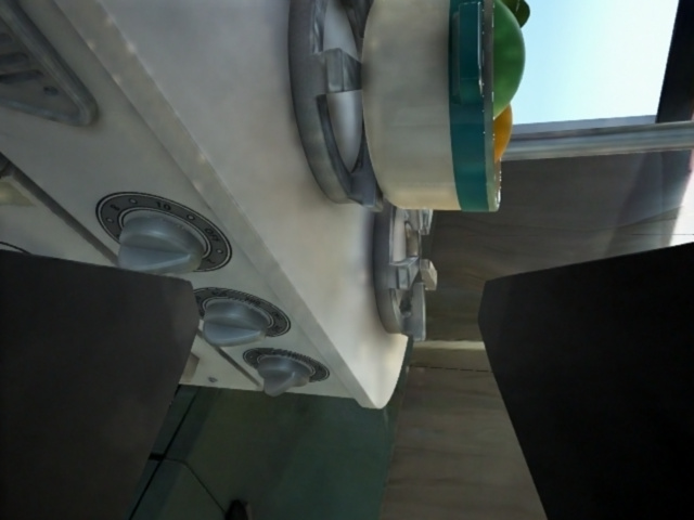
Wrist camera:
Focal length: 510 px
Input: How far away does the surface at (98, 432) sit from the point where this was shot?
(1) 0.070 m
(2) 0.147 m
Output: 1
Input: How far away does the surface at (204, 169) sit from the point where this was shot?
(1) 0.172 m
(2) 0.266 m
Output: 1
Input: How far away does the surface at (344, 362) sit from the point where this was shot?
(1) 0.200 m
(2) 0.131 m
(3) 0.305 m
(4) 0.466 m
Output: 3
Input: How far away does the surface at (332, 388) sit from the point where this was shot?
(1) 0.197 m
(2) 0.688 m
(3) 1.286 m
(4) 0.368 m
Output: 4
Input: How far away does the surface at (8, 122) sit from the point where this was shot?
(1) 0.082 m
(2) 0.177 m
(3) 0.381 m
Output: 2
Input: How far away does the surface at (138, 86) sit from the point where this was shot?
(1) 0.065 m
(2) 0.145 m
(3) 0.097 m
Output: 2
